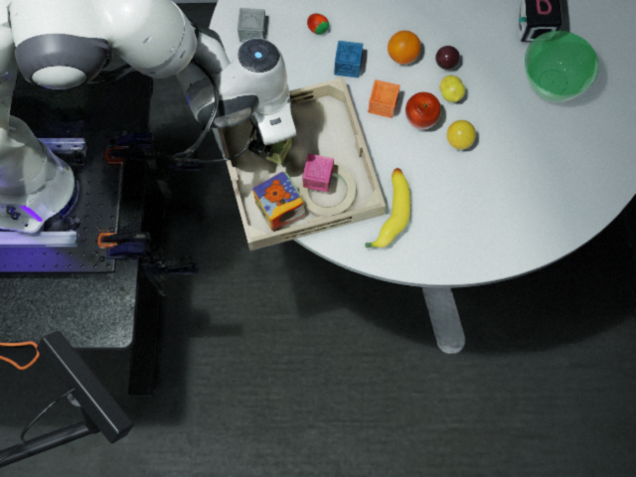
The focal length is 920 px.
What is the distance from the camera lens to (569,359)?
8.087 ft

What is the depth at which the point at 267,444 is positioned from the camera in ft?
7.928

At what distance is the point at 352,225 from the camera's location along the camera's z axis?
1.837 meters

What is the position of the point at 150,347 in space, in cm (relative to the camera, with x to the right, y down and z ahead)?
(-44.1, 28.6, 240.9)

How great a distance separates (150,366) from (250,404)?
0.287 m

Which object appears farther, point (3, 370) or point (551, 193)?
point (3, 370)

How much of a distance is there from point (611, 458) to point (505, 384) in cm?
32.7

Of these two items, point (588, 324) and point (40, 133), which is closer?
point (40, 133)

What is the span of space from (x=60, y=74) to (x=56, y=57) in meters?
0.026

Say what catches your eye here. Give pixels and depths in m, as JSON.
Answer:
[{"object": "dark purple plum", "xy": [450, 57], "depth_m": 1.902}, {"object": "yellow banana", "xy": [402, 217], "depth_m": 1.800}, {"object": "pink block", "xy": [316, 164], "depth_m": 1.802}, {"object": "green bowl", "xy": [562, 57], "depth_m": 1.929}, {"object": "yellow fruit", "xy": [447, 88], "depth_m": 1.881}, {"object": "red apple", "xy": [423, 107], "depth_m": 1.841}]

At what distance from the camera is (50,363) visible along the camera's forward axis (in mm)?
1258

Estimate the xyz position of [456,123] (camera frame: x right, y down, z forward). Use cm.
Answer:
(28.0, -23.2, 184.8)

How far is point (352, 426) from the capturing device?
242.5 cm

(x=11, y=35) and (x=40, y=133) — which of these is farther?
(x=40, y=133)

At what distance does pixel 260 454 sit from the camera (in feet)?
7.903

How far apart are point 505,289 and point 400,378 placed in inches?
15.07

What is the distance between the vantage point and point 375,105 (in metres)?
1.882

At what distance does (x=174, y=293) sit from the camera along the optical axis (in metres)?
2.556
